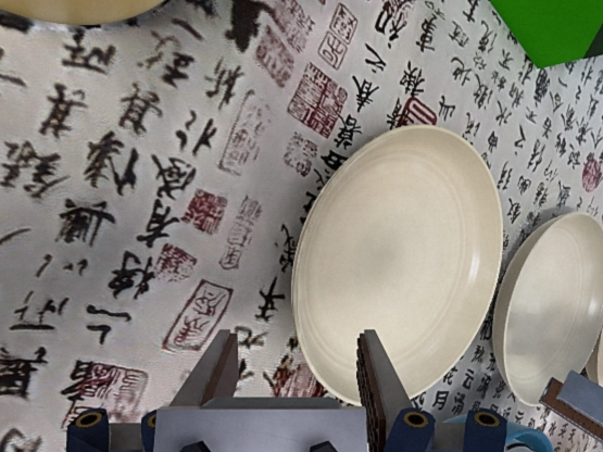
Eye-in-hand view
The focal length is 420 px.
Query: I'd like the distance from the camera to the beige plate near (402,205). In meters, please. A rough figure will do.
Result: 0.30 m
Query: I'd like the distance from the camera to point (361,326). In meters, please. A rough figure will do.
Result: 0.30 m
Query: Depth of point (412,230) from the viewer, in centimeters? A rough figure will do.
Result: 31 cm
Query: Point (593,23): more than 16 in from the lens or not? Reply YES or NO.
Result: NO
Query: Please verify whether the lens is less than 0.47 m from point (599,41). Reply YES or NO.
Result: YES
